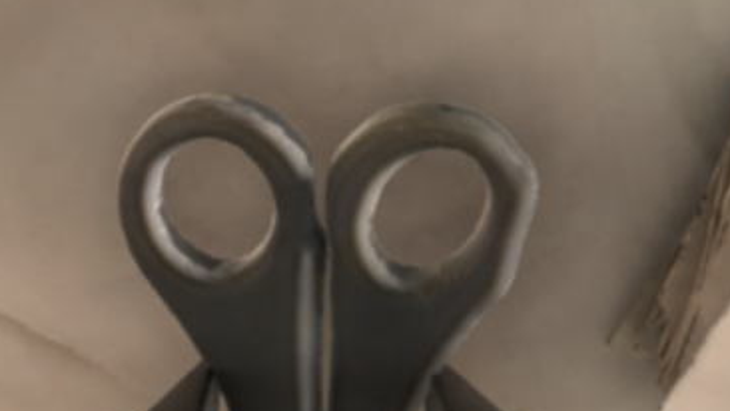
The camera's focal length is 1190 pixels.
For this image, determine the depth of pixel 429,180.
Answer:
18.8cm.
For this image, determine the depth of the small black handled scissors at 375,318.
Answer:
16.6cm.
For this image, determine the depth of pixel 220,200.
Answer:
18.8cm.
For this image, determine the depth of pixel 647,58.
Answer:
17.9cm.
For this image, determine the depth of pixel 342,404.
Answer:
17.4cm.
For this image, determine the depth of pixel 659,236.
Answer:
19.5cm.
